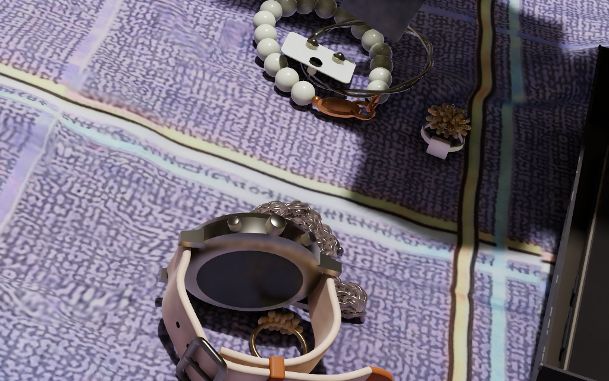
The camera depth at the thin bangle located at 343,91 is 55.9 cm.
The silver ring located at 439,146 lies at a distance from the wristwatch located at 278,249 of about 14.5 cm.
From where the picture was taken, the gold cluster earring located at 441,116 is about 56.2 cm away.
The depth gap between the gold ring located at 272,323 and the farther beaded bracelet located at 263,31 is 12.5 cm.
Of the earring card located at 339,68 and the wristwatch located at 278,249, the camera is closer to the wristwatch.
